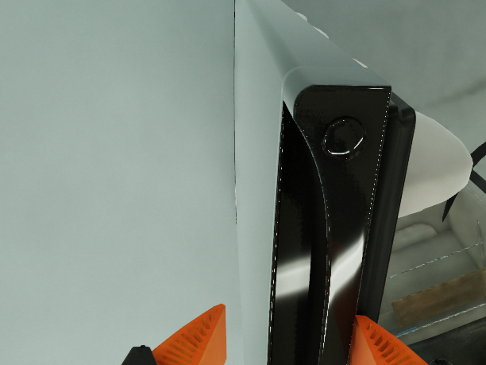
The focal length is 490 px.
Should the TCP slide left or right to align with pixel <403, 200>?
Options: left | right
right
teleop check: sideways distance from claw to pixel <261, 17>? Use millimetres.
Left by 17 millimeters.
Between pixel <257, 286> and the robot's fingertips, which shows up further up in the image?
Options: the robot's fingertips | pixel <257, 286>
pixel <257, 286>
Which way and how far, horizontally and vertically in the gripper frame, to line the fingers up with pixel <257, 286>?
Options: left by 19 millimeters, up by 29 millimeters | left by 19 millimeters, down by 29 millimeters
left by 19 millimeters, down by 29 millimeters
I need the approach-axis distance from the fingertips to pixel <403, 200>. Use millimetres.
30 millimeters.
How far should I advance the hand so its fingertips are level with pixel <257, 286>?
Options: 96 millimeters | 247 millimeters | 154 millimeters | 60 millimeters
96 millimeters
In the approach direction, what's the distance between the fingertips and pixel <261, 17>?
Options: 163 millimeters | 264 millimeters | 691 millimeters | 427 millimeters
163 millimeters
